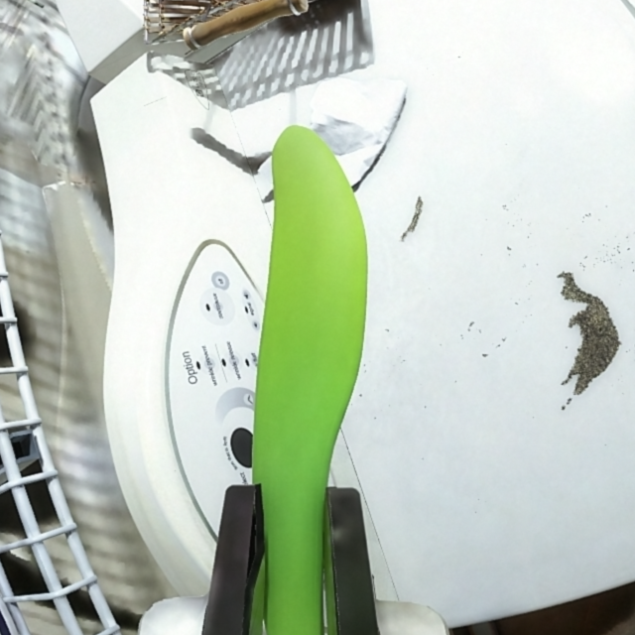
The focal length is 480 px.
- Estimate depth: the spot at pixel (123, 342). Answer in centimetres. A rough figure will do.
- Roughly 37 centimetres.
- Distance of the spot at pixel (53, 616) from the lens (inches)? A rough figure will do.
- Approximately 16 inches.
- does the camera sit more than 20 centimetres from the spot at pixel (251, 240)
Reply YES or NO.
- YES
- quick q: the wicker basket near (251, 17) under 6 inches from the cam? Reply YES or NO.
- NO
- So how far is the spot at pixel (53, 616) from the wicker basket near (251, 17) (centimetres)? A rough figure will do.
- That's roughly 62 centimetres.
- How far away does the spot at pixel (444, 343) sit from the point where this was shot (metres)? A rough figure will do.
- I'd estimate 0.40 metres.
